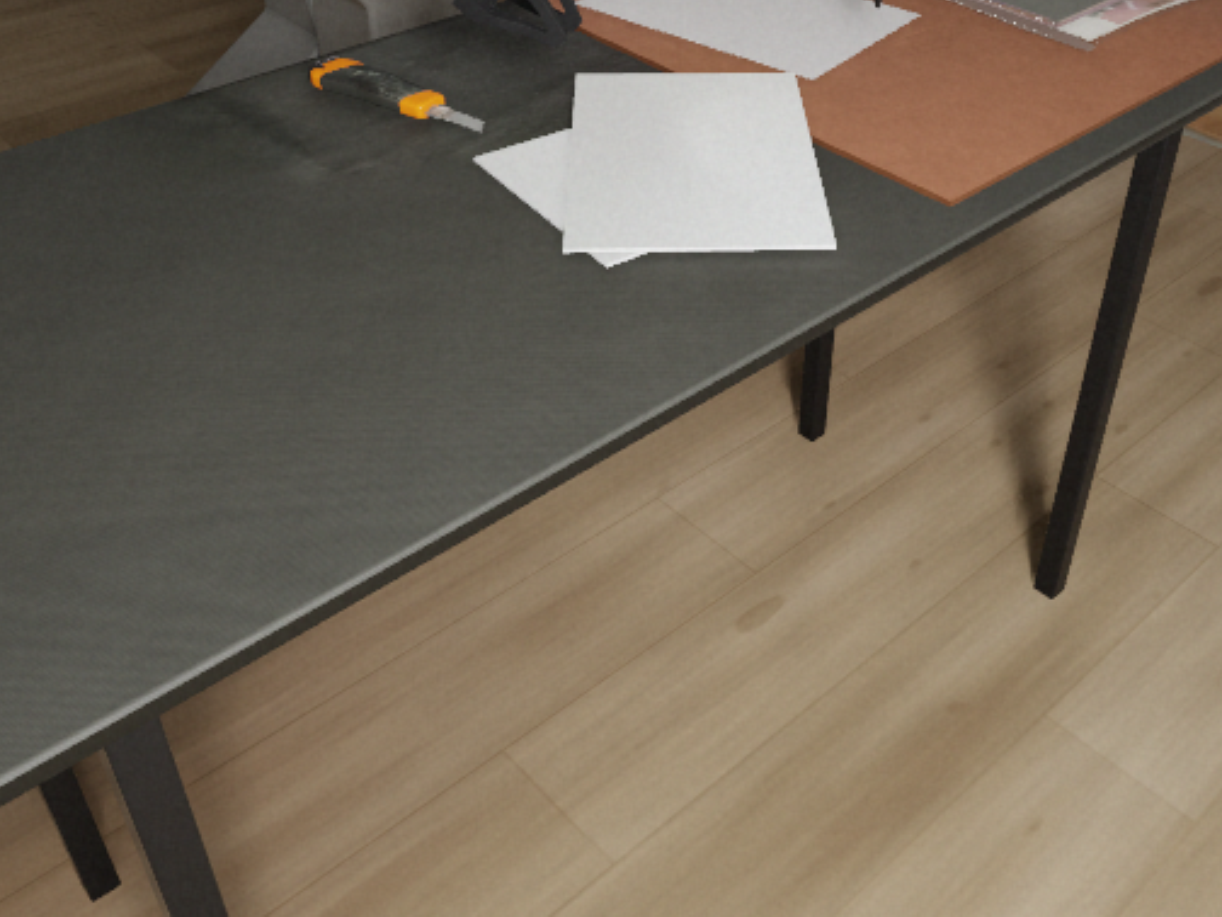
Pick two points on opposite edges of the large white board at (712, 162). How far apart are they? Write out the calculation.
True size ≈ 20.1 cm
Opposite edges: (569, 162), (816, 162)
Size in pixels = 816 - 569 = 247 px
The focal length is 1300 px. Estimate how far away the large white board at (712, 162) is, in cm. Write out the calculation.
Depth = focal length × true size / size in pixels = 1300 × 20.1 / 247 = 105.8 cm
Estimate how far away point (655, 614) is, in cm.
160.6
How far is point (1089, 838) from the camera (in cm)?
136.9
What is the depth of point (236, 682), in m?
1.507
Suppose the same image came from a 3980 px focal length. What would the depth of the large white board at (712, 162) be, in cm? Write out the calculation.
Depth = focal length × true size / size in pixels = 3980 × 20.1 / 247 = 323.9 cm
